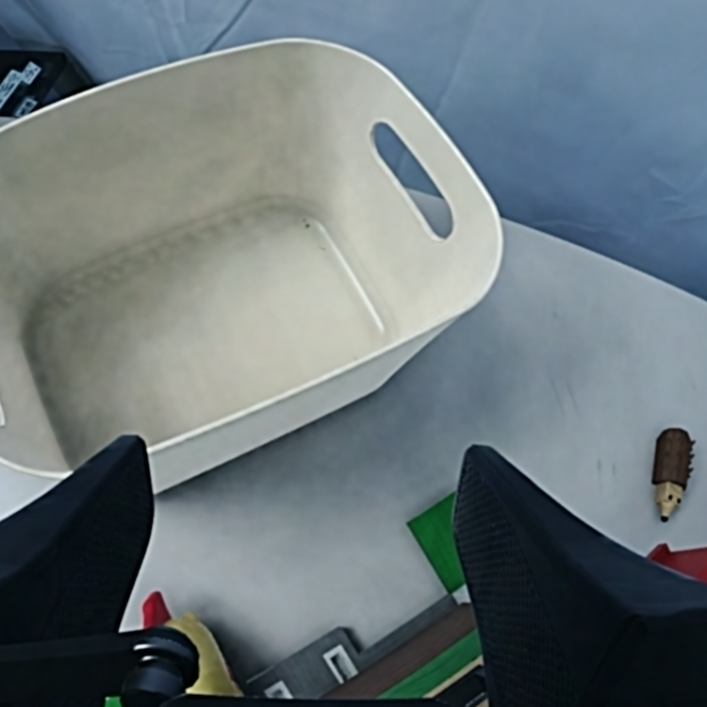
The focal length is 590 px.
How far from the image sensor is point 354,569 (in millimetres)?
334

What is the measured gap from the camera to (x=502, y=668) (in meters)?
0.090

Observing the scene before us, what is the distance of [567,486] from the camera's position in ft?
1.263

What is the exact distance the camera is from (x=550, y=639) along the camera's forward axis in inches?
2.89

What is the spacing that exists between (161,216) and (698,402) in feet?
1.437

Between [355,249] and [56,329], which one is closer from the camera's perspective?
[56,329]

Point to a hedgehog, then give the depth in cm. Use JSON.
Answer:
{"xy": [667, 461], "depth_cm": 39.4}

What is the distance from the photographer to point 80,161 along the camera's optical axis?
0.281m

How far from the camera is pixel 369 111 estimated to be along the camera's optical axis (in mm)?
315

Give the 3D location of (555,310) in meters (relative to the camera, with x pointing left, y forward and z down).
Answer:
(-0.155, 0.437, -0.036)

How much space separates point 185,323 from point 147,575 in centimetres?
15.9

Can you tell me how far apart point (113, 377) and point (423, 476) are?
20.4 centimetres

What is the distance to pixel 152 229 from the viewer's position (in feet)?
1.194

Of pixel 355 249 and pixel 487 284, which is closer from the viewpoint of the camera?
pixel 487 284

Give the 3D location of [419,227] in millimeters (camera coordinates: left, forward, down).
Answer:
(-37, 323, -70)

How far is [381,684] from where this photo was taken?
0.855 ft

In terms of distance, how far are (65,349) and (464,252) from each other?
24.7 cm
